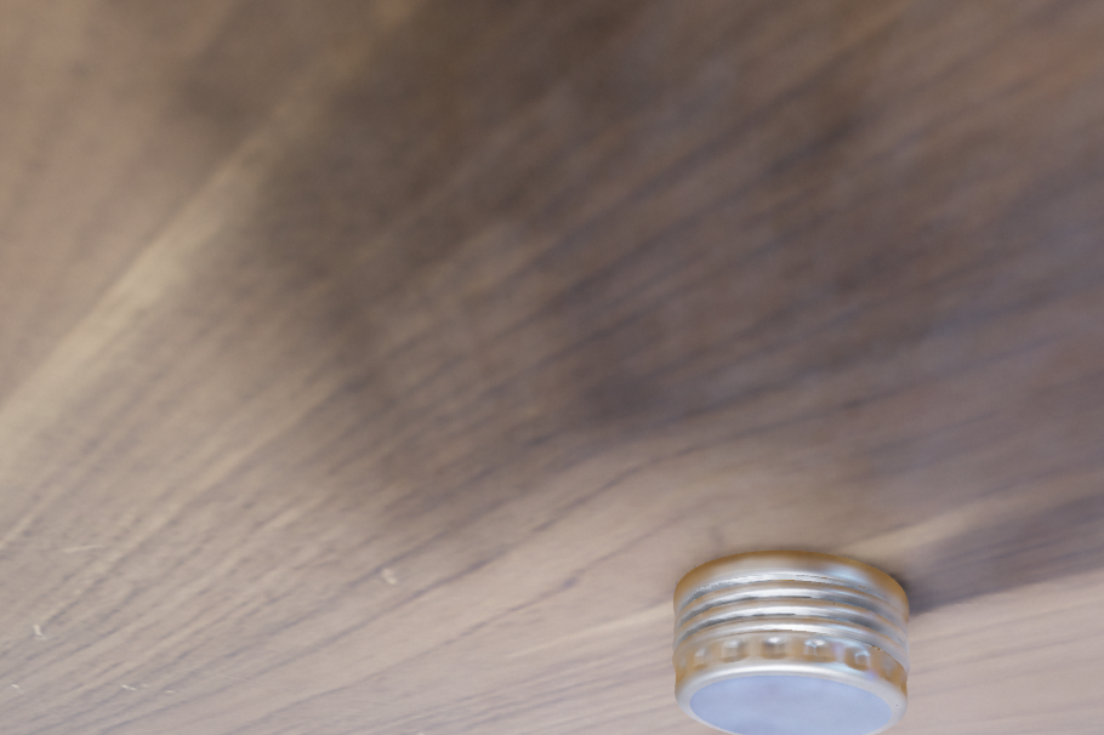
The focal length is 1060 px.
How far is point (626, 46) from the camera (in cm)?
9.2
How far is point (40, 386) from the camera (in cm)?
14.8
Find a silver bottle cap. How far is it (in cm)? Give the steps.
Location: (848, 617)
Opposite edges: (672, 646), (908, 650)
Apparent size = √((908 − 672)² + (650 − 646)²) = 236 px
Real size ≈ 3.7 cm
Distance from the camera = focal length × real size / apparent size = 1060 × 3.7 / 236 = 16.6 cm
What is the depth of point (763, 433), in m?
0.14
